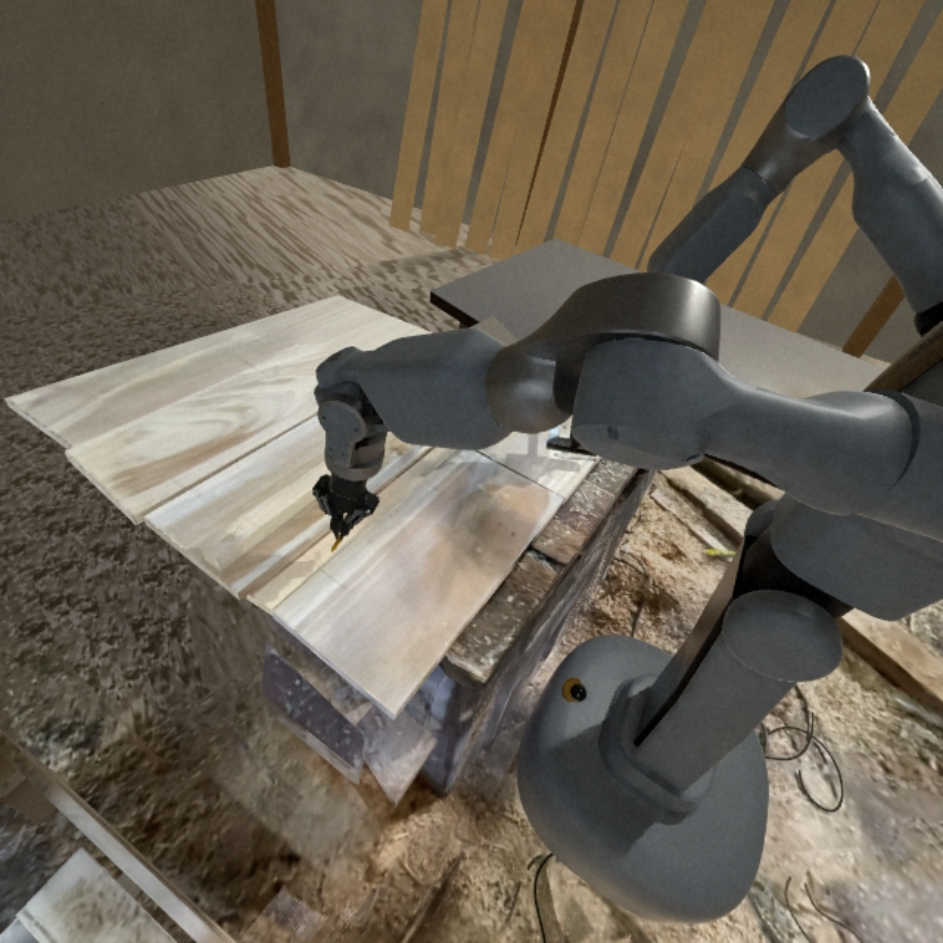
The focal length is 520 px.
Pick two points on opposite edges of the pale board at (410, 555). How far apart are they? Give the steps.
True size: about 24.3 cm
Edge pixels: (371, 525), (480, 610)
Size in the image = sqrt((480 - 371)^2 + (610 - 525)^2) = 138 px
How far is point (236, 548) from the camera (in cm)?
78.7
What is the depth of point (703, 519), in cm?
206.1
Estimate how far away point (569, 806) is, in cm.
110.4
